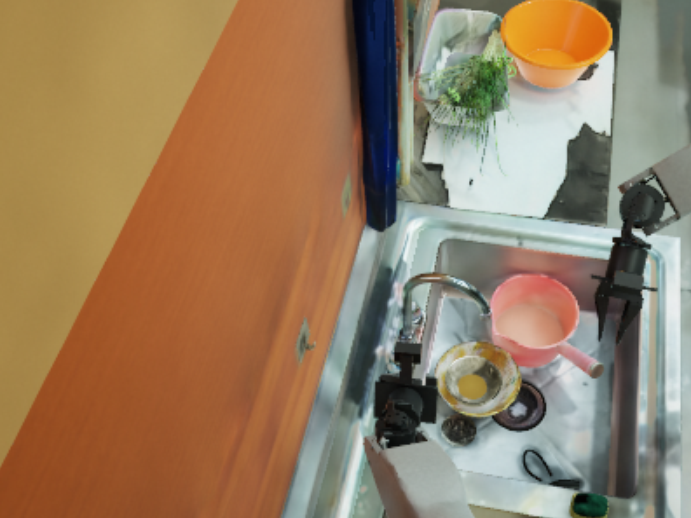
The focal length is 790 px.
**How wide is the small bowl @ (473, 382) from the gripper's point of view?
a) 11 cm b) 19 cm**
a

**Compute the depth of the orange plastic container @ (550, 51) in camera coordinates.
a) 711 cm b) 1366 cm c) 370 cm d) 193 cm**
d

